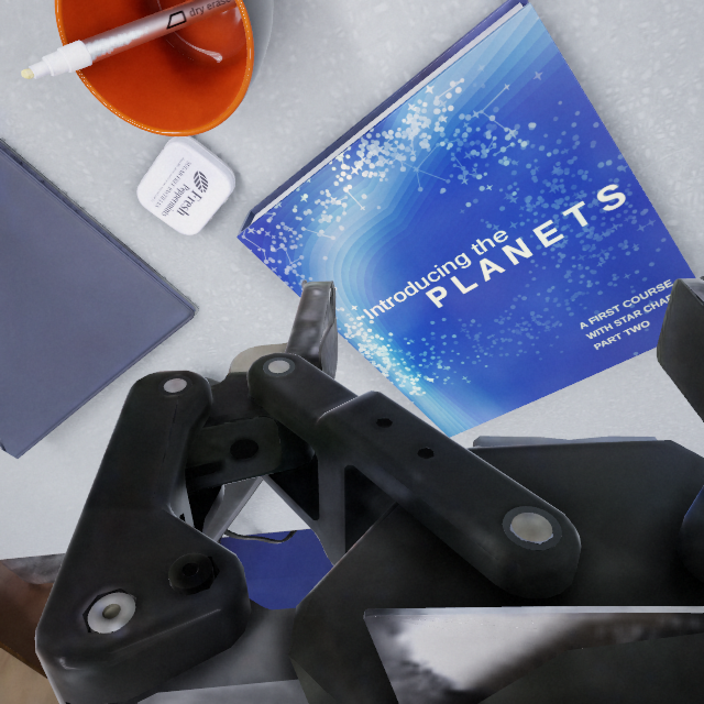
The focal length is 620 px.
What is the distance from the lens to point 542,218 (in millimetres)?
363

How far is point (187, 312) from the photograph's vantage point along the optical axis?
48.2cm

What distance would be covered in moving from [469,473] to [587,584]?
0.019 meters

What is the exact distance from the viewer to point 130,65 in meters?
0.317

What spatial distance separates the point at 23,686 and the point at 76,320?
1.040m

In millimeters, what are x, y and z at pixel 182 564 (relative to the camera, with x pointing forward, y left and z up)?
(74, 20, -25)

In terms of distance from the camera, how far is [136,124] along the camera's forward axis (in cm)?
29.9

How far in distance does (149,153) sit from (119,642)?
0.386 meters

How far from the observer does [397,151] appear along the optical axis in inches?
13.63

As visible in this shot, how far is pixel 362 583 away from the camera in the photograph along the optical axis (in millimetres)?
76

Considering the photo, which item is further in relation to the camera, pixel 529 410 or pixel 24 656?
pixel 24 656

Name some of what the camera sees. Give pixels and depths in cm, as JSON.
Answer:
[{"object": "small white tin", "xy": [166, 185], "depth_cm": 40.0}, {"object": "dry erase marker", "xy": [62, 56], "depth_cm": 27.1}]

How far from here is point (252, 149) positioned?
0.392 meters

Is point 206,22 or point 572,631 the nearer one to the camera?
point 572,631

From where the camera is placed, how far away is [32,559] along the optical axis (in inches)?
65.90

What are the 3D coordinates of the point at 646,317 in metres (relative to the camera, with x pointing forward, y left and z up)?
(0.401, -0.191, 0.022)

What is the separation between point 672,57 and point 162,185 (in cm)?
30.6

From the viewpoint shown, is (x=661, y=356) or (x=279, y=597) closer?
(x=661, y=356)
